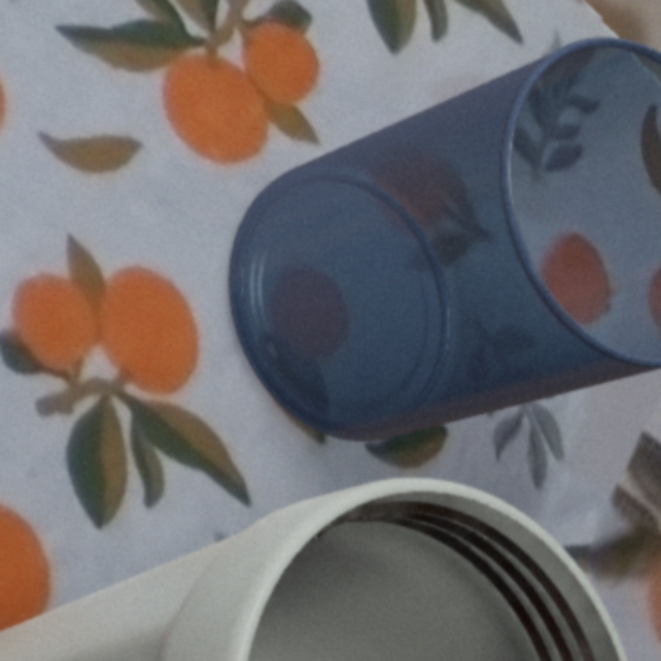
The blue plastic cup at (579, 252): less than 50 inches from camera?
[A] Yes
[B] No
[A]

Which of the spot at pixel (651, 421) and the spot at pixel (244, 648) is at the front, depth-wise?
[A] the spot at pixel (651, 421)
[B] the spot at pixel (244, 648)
[B]

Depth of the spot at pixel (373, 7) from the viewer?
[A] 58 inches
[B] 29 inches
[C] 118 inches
[B]

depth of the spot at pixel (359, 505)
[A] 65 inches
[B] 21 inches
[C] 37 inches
[B]

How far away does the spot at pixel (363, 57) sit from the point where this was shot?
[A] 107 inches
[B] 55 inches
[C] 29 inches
[C]

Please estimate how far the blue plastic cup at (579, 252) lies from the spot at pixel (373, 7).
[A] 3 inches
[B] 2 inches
[A]

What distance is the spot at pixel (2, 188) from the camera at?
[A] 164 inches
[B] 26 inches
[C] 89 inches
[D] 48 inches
[B]

